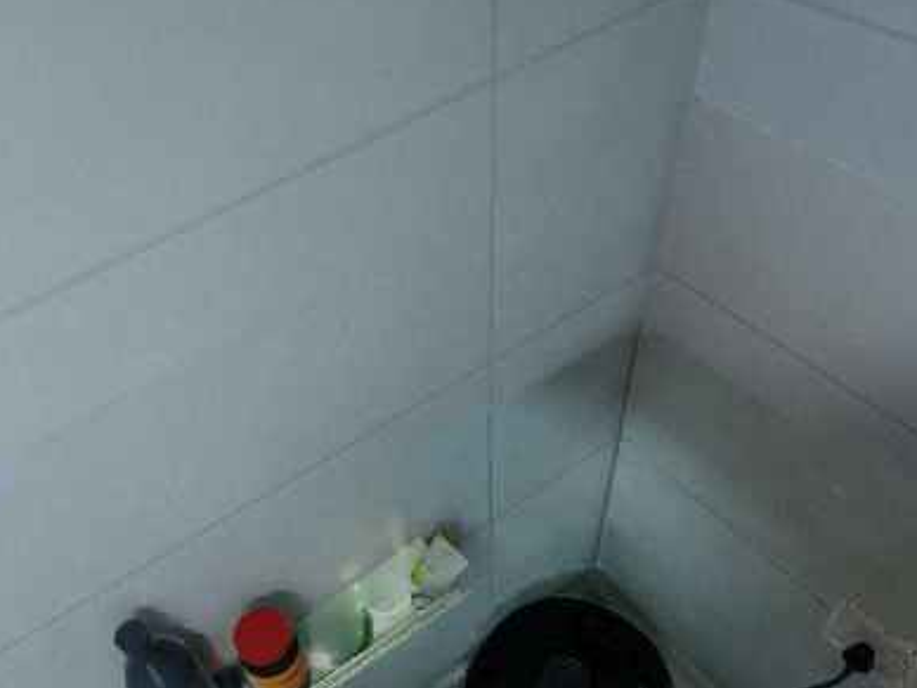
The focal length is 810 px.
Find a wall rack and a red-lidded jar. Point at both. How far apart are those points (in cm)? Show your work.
Wall rack: pixel (327, 641), depth ≈ 90.6 cm
Red-lidded jar: pixel (275, 667), depth ≈ 79.9 cm
Difference across the image ≈ 4.8 cm
Depth difference = 90.6 − 79.9 = 10.7 cm
Straight-line distance = √(difference across the image² + depth difference²) = √(4.8² + 10.7²) = 11.7 cm
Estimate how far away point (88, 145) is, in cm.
46.1
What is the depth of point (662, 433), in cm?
103.0
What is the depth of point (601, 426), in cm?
106.4
